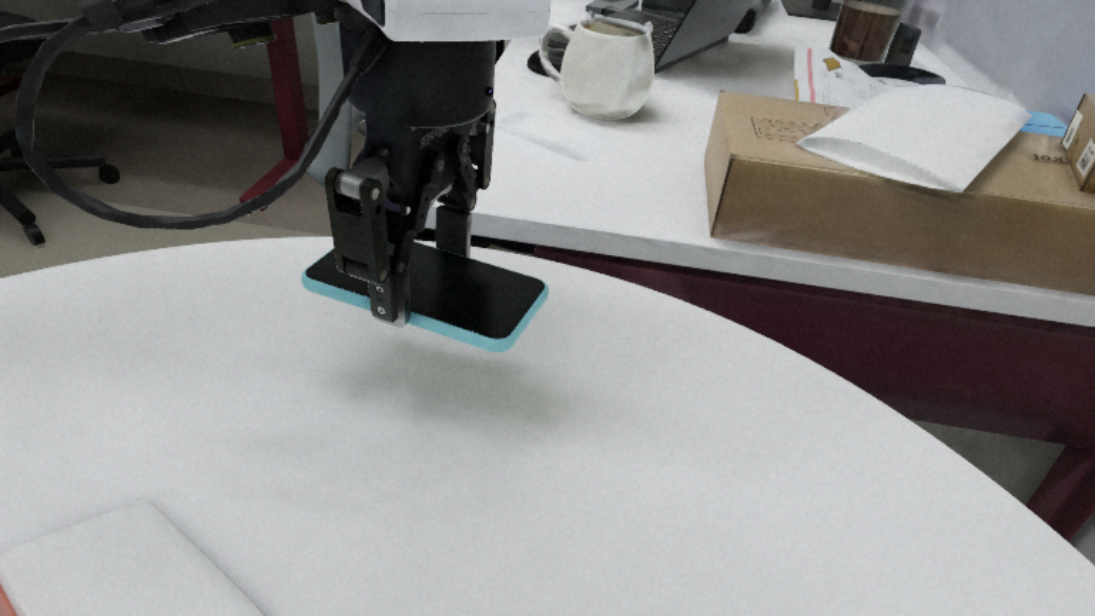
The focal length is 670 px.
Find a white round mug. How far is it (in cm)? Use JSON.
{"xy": [603, 77], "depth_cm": 80.0}
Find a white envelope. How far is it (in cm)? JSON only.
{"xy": [967, 127], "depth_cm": 63.9}
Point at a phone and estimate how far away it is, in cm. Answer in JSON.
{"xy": [458, 295], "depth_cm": 40.4}
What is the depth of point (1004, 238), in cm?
58.3
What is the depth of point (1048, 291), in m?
0.60
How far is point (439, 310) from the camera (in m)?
0.39
